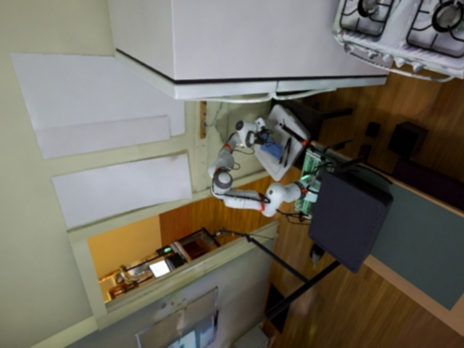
From the camera, how far is the white plastic bin @ (296,148)? Tell me briefly. Answer: Maybe 2.11 meters.
Depth check: which is nearer the camera, the stove @ (415,17) or the paper sheet @ (104,138)? Tell me briefly. Answer: Should be the stove.
What is the true 3D distance from the white plastic bin @ (296,148) to the fridge door @ (304,83)? Answer in a sentence. Answer: The distance is about 0.74 meters.
How far is the large paper sheet @ (120,193) from where the picture was taken? Tell me briefly. Answer: Looks like 1.84 meters.
